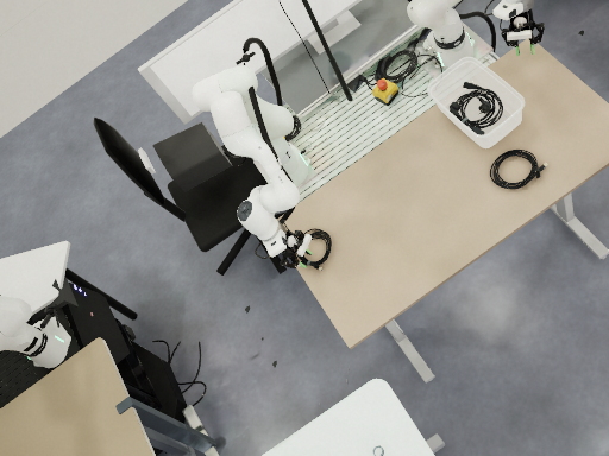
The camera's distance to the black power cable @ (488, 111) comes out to 275 cm.
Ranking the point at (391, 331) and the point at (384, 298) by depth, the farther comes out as the point at (391, 331).
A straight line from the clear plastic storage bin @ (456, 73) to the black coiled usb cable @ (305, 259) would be 88 cm long.
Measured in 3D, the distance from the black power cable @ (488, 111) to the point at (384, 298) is 78 cm.
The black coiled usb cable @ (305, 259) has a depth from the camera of 276 cm.
